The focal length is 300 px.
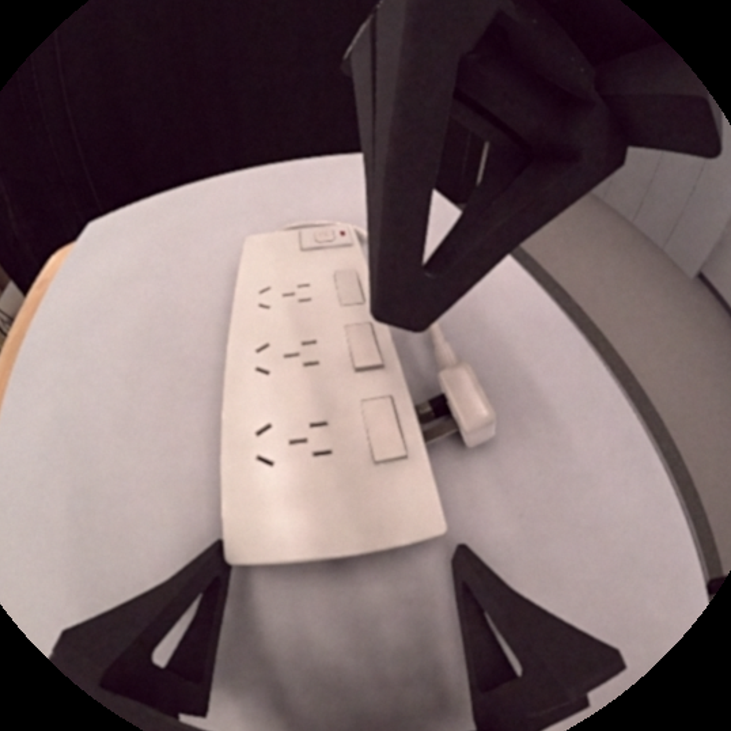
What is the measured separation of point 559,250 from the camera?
1.416 metres

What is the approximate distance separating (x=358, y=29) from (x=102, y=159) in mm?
1154

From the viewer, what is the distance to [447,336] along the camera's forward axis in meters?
0.187

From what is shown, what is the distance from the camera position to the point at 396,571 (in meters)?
0.111

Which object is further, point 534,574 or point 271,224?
point 271,224

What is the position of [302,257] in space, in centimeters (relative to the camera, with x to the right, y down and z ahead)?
(-4.2, -7.2, 18.9)

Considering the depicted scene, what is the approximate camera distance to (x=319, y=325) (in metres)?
0.155

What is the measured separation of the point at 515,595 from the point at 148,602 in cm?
10.4

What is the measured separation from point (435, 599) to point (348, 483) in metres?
0.070

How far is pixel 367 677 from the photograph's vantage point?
0.262 ft

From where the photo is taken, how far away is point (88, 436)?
5.07 inches

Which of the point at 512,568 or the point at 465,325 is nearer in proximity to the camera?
the point at 512,568

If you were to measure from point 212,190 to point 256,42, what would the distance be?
1009mm

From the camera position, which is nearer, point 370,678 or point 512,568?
point 370,678

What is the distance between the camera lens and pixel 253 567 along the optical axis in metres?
0.107

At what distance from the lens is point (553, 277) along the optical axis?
1.248m

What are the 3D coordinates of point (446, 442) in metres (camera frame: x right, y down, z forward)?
(0.041, 0.039, 0.147)
